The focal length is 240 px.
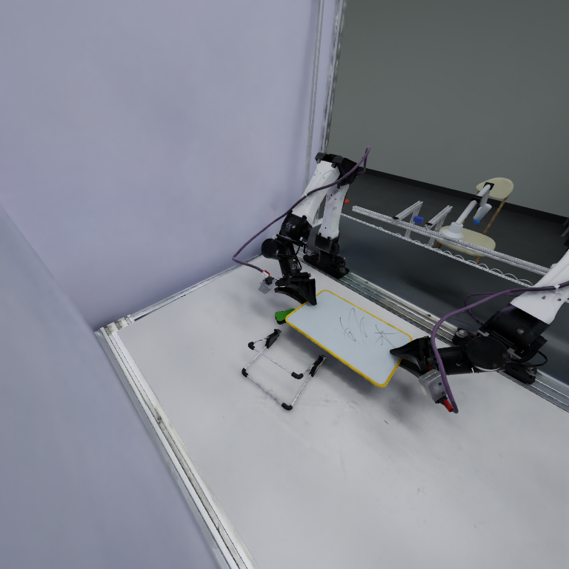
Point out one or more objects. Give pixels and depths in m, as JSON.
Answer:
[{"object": "whiteboard easel stand", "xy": [271, 339], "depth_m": 0.698}]

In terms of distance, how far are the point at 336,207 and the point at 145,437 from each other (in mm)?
801

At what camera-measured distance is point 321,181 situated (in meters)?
0.711

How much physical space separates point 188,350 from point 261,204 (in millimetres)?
653

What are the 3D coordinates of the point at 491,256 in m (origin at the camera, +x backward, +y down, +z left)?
(-1.271, -0.144, -1.076)

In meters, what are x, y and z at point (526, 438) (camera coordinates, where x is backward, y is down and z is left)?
(-0.551, 0.348, -0.545)

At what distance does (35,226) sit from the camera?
567 millimetres

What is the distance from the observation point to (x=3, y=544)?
84 mm

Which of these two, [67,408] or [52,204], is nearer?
[67,408]

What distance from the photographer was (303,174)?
1.137m

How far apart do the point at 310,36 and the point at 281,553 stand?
1364mm

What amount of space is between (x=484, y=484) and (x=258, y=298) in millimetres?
711

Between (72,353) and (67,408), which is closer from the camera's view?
(67,408)

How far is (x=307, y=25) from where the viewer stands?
807mm

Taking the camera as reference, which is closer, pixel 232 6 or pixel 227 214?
pixel 232 6

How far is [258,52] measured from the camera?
73.7cm

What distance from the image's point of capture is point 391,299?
896 mm

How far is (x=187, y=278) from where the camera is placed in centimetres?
95.0
